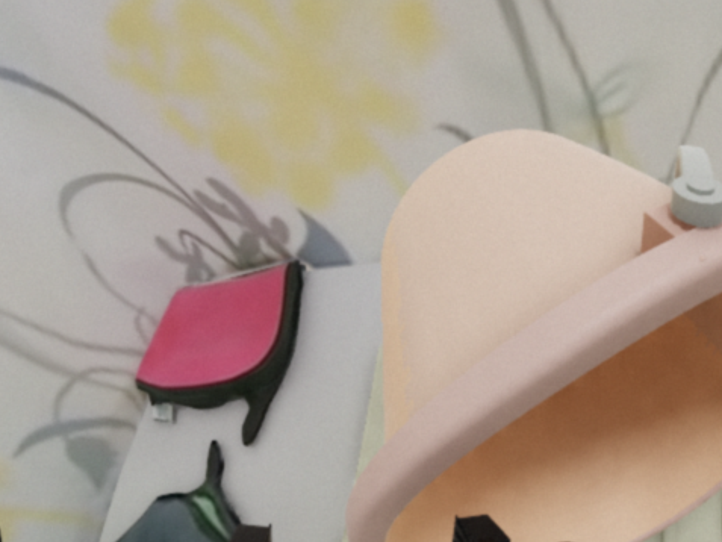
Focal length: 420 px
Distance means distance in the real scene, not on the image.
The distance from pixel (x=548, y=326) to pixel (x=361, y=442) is 9.4 in.
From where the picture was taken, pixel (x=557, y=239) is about 4.0 in away.
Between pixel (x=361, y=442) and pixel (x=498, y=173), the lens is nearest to pixel (x=498, y=173).
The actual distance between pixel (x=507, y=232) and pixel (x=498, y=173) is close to 1.6 in.
